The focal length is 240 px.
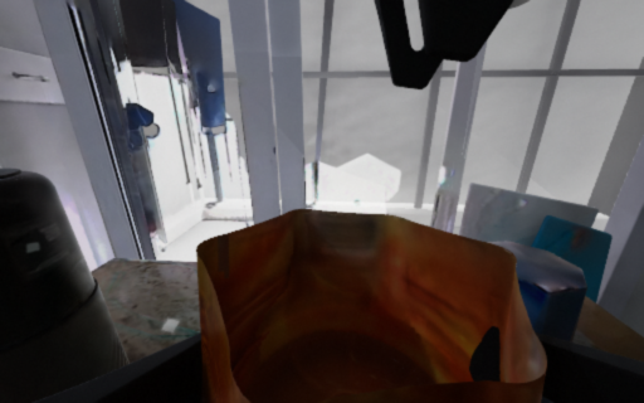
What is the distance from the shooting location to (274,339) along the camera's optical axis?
0.085 metres

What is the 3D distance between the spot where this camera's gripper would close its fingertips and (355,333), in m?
0.029

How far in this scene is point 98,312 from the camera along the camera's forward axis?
0.554ft

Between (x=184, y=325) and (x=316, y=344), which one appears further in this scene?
(x=184, y=325)

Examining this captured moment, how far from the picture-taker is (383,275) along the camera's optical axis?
3.36 inches

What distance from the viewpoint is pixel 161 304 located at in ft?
0.942

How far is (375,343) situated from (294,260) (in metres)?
0.047

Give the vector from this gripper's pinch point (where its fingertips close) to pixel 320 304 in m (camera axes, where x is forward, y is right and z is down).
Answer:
(0.023, -0.007, -0.001)

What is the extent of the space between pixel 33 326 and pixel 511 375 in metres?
0.218

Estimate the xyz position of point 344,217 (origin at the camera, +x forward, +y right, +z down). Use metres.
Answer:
(0.075, 0.007, 0.005)

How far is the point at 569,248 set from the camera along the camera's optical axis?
24.61 inches

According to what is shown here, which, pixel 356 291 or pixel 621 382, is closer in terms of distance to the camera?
pixel 621 382

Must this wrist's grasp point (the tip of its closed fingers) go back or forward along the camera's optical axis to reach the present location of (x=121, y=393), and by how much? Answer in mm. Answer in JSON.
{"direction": "back", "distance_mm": 34}

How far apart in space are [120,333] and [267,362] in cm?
26.3

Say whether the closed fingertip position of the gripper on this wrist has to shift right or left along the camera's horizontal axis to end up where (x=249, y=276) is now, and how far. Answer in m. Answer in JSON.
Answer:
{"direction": "left", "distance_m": 0.025}

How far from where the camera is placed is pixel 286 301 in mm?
85

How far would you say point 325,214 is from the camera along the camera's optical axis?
75mm

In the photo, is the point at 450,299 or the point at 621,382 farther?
the point at 450,299

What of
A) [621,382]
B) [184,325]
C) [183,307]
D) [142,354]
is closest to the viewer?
[621,382]

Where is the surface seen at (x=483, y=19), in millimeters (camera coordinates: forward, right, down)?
(70, 47, -53)

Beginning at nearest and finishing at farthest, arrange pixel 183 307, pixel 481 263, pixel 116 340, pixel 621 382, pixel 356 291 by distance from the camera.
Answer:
pixel 621 382 < pixel 481 263 < pixel 356 291 < pixel 116 340 < pixel 183 307

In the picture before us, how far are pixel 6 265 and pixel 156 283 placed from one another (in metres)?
0.221

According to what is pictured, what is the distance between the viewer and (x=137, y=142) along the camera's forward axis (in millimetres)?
1230

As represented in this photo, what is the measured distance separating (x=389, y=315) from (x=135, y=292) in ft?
1.141

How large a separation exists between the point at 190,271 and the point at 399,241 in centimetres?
35.8

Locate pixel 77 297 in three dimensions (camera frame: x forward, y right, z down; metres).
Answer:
(0.154, -0.157, 0.062)

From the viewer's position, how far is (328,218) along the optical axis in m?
0.075
